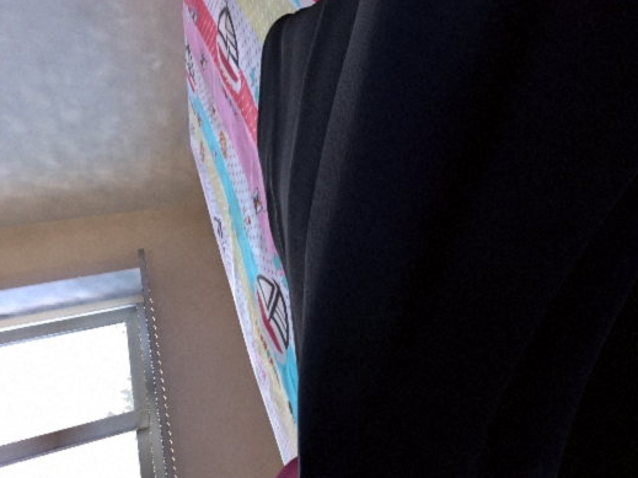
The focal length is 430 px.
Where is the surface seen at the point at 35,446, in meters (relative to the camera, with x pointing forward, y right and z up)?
(1.323, -0.905, -0.661)

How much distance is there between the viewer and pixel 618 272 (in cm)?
7.2

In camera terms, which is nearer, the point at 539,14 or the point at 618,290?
the point at 539,14

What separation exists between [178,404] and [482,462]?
1388 millimetres

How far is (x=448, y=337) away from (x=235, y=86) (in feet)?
2.79

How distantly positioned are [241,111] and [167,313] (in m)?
0.94

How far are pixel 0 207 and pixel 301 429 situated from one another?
1.88 m

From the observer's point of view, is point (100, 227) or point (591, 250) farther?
point (100, 227)

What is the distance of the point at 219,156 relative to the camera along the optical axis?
1087mm

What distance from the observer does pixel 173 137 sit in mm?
1585

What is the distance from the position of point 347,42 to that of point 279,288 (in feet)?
2.18

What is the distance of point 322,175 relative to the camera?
10.9 centimetres

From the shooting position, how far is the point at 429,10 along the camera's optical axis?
58 mm

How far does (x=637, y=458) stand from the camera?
0.14 meters

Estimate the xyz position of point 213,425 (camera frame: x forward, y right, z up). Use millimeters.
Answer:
(1302, -328, -574)

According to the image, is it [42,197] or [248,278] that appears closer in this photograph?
[248,278]

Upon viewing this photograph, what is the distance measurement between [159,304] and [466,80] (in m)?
1.61

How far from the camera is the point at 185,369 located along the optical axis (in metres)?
1.40

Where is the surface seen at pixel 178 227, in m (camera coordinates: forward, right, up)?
(1.776, -0.593, 0.046)

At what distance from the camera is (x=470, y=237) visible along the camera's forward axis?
0.07 meters

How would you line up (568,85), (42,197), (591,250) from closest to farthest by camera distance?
(568,85) → (591,250) → (42,197)

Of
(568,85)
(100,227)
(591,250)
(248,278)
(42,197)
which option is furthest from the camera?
(100,227)

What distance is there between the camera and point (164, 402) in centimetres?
129.2
